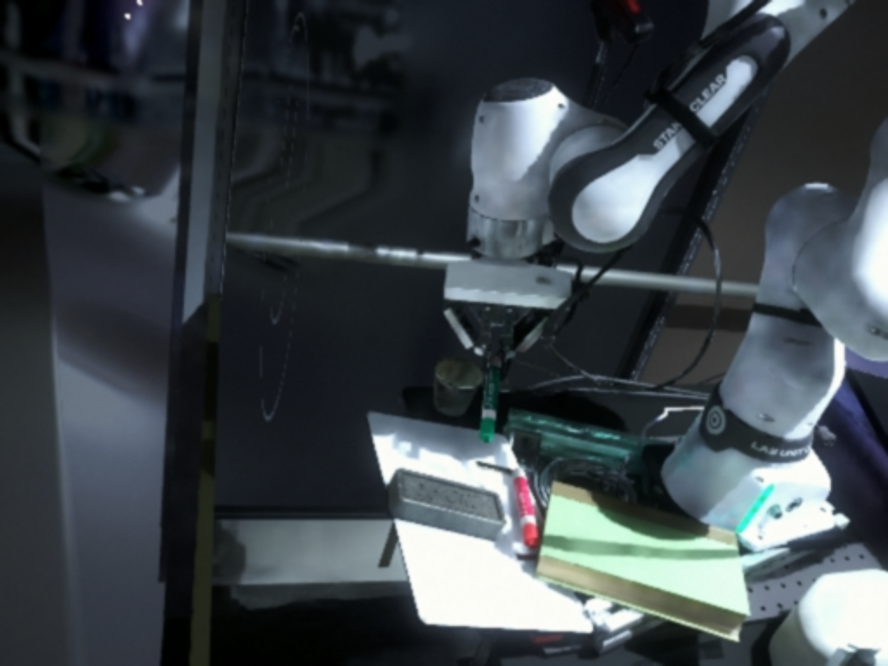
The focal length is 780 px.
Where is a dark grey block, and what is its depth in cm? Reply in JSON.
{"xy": [458, 514], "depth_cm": 81.9}
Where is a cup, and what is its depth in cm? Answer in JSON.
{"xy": [450, 403], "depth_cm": 106.8}
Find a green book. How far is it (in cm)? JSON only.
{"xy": [694, 592], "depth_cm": 79.7}
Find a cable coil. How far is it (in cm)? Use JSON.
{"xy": [566, 463], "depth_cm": 102.5}
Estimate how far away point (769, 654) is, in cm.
86.6
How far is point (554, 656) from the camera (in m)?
0.802
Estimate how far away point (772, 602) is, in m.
0.918
